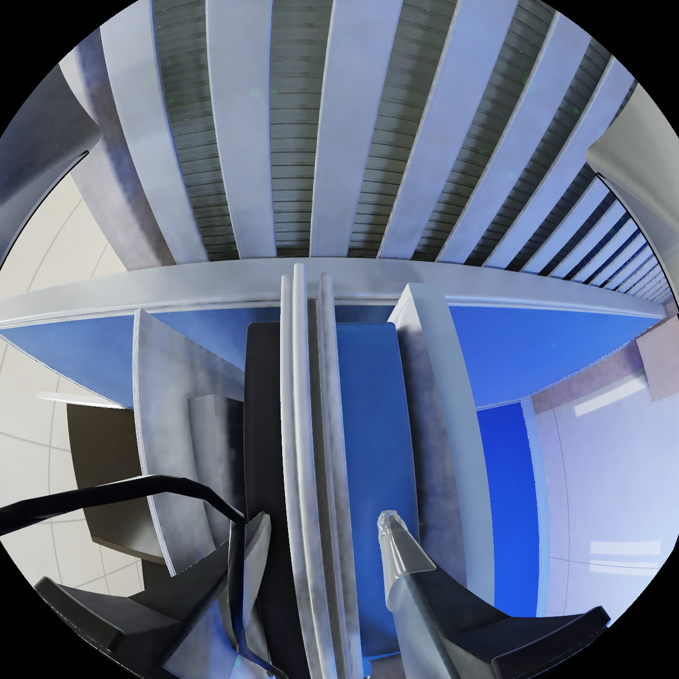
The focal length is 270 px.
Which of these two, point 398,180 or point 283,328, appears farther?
point 398,180

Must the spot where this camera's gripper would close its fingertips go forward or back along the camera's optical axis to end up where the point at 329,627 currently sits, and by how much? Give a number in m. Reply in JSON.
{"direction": "back", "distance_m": 0.040}

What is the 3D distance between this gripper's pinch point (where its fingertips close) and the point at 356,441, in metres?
0.043

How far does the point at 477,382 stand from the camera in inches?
17.34

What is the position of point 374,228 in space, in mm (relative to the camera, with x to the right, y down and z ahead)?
(25, -80, 184)

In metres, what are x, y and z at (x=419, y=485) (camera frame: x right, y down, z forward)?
(0.040, 0.073, 0.118)

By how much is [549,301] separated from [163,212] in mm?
308

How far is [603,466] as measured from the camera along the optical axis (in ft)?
1.479

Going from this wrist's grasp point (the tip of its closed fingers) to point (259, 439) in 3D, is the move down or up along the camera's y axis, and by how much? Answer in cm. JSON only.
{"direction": "up", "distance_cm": 3.1}

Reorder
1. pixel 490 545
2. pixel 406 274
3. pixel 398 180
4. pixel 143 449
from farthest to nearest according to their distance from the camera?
1. pixel 406 274
2. pixel 398 180
3. pixel 490 545
4. pixel 143 449

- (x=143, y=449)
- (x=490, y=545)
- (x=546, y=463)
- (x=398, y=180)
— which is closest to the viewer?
(x=143, y=449)

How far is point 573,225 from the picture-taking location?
154 mm

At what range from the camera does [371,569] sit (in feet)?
0.307

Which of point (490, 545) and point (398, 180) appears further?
point (398, 180)

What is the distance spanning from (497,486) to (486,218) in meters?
0.835

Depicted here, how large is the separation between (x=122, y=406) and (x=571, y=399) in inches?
46.59

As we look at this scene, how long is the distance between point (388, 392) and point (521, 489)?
0.910 metres

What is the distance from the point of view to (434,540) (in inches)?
3.85

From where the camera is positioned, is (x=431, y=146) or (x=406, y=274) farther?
(x=406, y=274)

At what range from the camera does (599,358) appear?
0.472 m

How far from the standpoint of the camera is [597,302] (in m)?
0.215

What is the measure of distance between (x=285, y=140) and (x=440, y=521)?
0.676 ft

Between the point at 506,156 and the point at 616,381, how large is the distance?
0.770 meters

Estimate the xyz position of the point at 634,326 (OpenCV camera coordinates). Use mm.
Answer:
(559, -25, 296)

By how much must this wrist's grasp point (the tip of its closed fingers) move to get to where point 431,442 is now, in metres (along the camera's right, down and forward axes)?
(0.049, -0.021, 0.035)

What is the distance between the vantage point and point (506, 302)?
19.0 centimetres

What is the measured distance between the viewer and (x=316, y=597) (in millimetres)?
48
